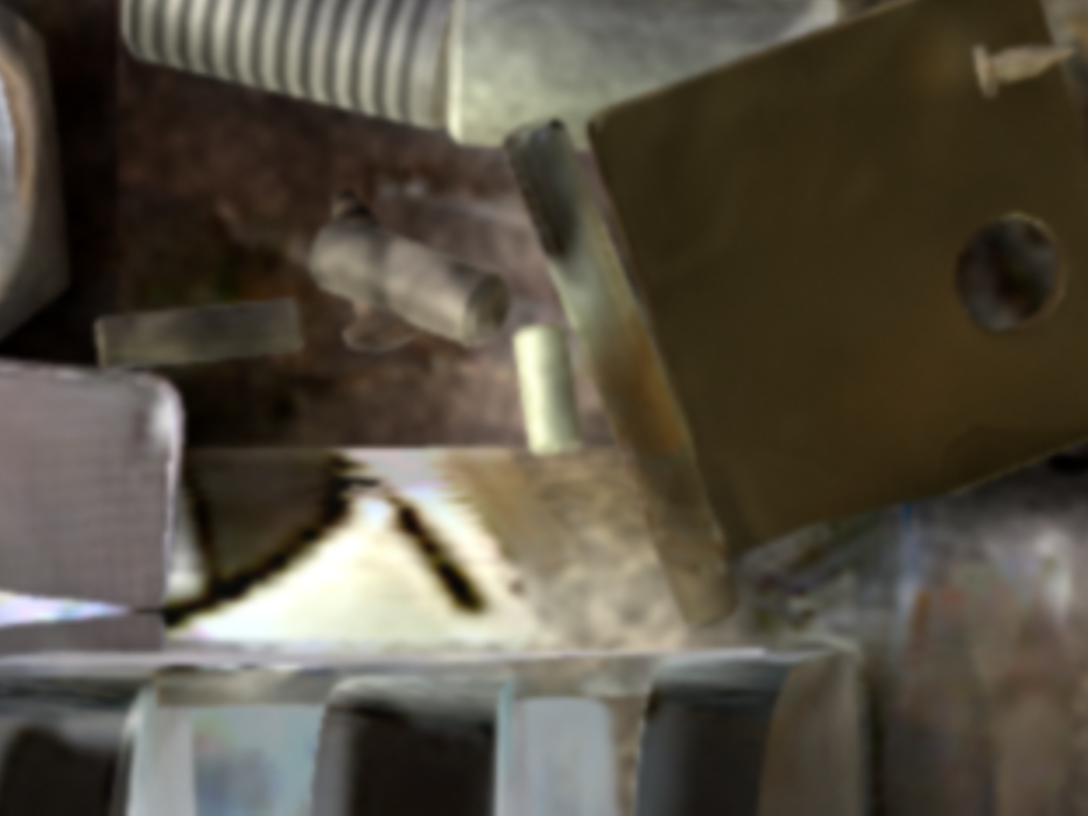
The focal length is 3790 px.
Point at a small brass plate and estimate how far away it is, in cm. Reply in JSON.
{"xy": [862, 404], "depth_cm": 29.1}
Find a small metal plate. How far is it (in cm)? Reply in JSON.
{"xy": [40, 492], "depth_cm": 29.1}
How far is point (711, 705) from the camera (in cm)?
24.4
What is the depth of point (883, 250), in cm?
29.0
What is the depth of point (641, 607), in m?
0.29
